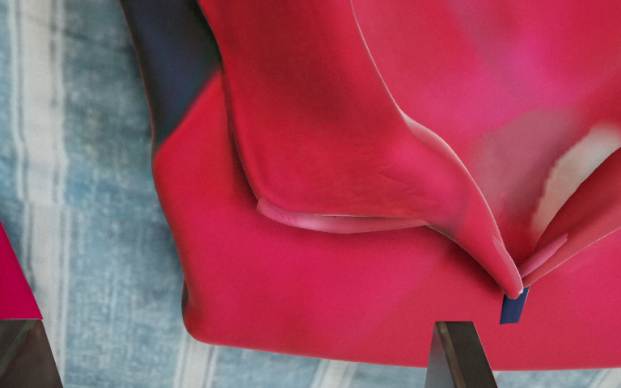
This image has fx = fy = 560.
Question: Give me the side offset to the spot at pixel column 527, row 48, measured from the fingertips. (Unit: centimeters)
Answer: Right: 8 cm

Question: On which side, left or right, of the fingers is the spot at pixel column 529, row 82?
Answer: Right

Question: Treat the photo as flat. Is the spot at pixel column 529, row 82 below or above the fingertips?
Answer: Above

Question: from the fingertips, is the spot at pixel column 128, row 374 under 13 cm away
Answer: No

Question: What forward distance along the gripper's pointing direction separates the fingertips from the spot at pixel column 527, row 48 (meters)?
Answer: 0.08 m

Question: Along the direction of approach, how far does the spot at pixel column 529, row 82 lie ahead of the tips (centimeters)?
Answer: 8 cm

